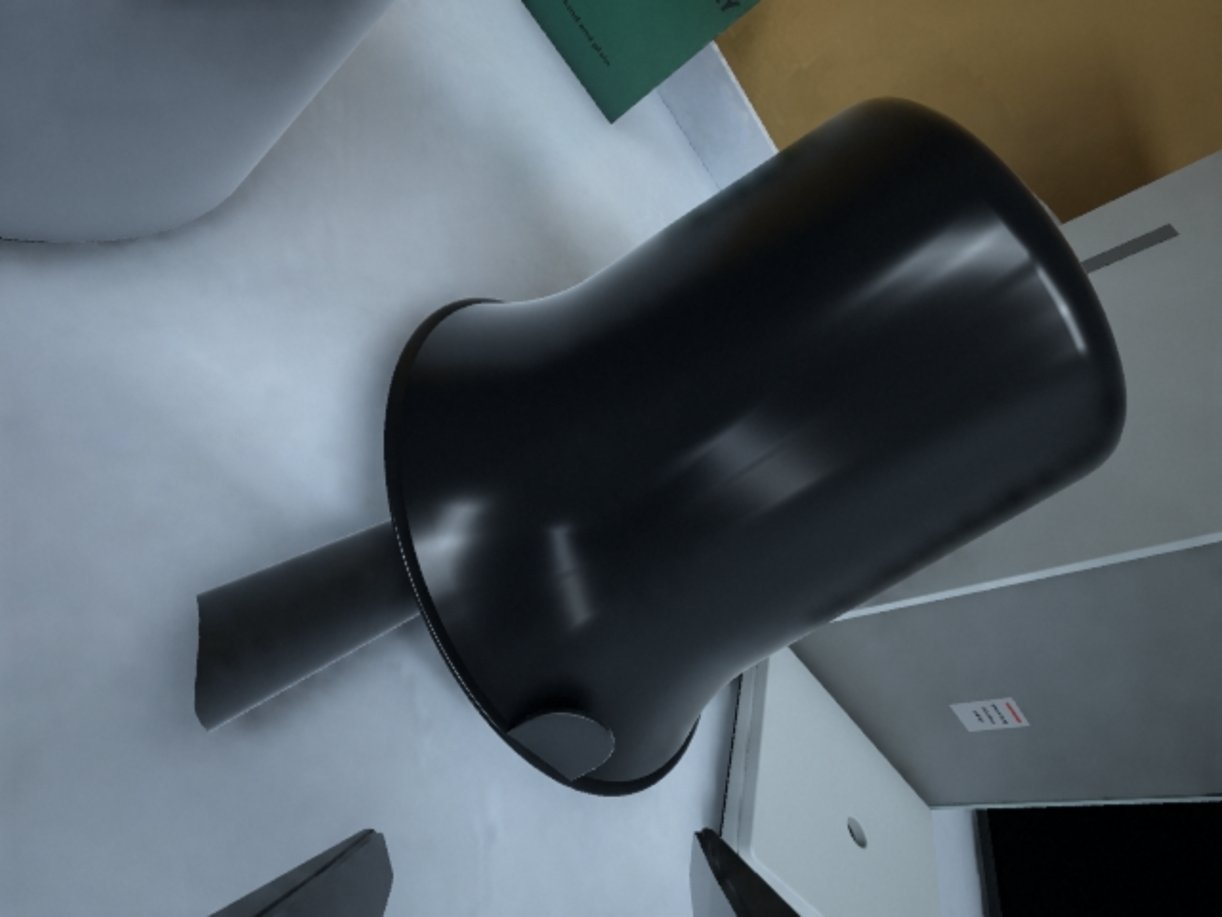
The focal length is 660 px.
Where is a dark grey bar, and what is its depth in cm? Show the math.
Pixel: (270, 623)
Endpoints: (273, 565), (314, 673)
Apparent span = sqrt((314 - 273)**2 + (673 - 565)**2) = 116 px
Actual span ~ 2.5 cm
Distance = focal length * actual span / apparent span = 660 * 2.5 / 116 = 14.2 cm
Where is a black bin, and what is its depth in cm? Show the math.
Pixel: (674, 461)
Endpoints: (429, 630), (1036, 197)
Apparent span = sqrt((1036 - 429)**2 + (630 - 197)**2) = 746 px
Actual span ~ 16.9 cm
Distance = focal length * actual span / apparent span = 660 * 16.9 / 746 = 15.0 cm
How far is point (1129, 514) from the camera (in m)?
0.233
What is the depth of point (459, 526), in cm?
16.5
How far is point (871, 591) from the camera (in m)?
0.185
